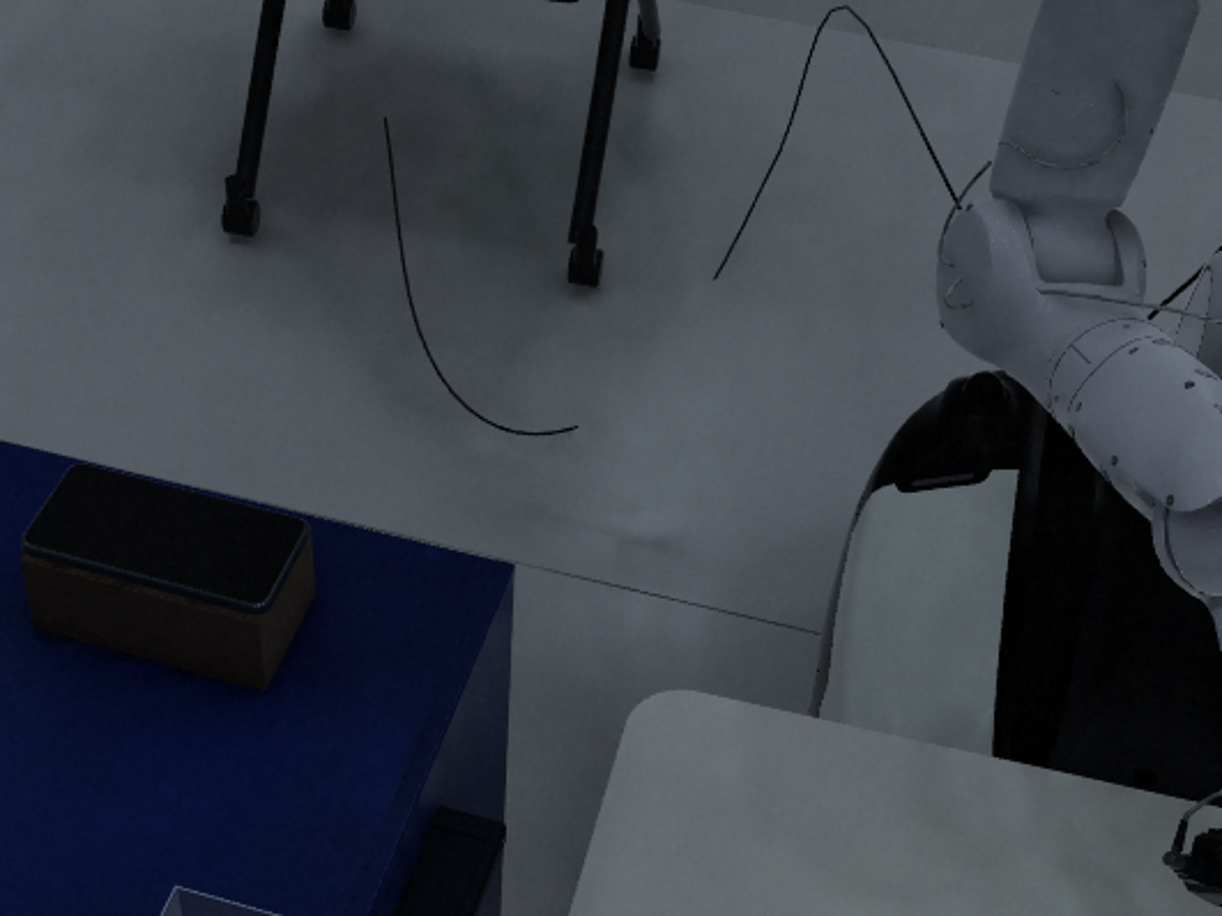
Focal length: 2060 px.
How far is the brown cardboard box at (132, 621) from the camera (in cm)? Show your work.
True size ≈ 16.5 cm
Edge pixels: (34, 627), (305, 612)
Size in pixels = √((305 − 34)² + (627 − 612)²) = 271 px
Depth = focal length × true size ÷ size in pixels = 2060 × 16.5 ÷ 271 = 125.4 cm
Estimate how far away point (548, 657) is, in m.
2.36
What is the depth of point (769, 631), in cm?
239.5
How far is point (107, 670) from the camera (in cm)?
123.5
